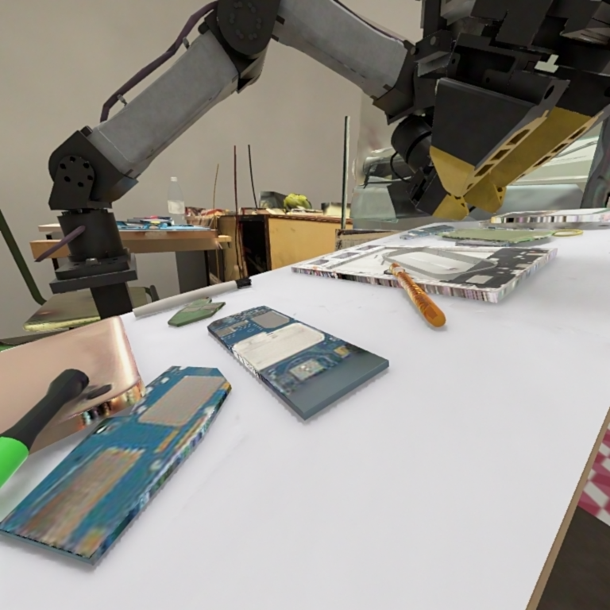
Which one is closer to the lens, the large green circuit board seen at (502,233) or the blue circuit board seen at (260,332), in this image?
The blue circuit board.

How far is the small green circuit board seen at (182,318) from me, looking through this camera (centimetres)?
21.7 centimetres.

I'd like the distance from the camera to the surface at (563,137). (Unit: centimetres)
19.2 centimetres.

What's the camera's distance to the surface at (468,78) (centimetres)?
16.7 centimetres.

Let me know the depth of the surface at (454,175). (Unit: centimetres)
18.6 centimetres.

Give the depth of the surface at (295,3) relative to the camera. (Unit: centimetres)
33.8 centimetres.

